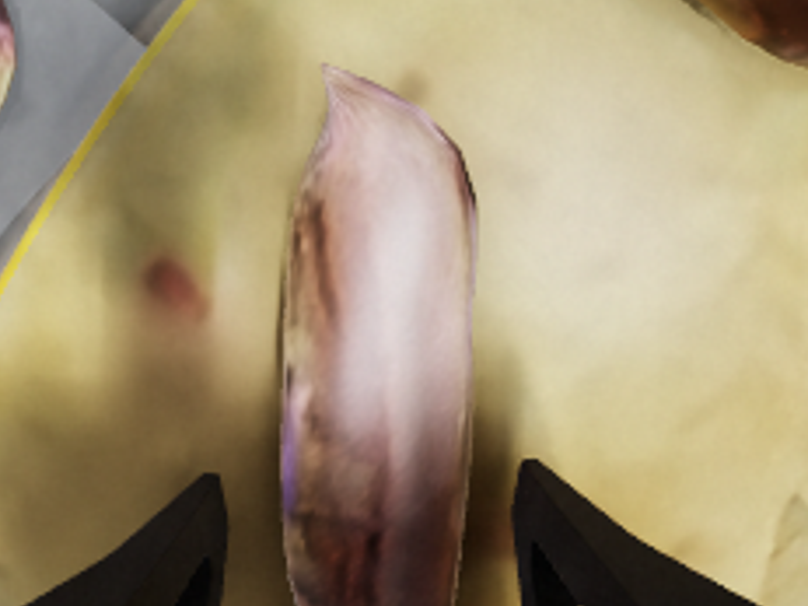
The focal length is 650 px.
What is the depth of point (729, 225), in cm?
11.0
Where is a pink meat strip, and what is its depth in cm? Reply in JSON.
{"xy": [365, 453], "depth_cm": 10.6}
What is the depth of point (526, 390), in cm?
11.7
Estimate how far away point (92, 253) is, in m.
0.116
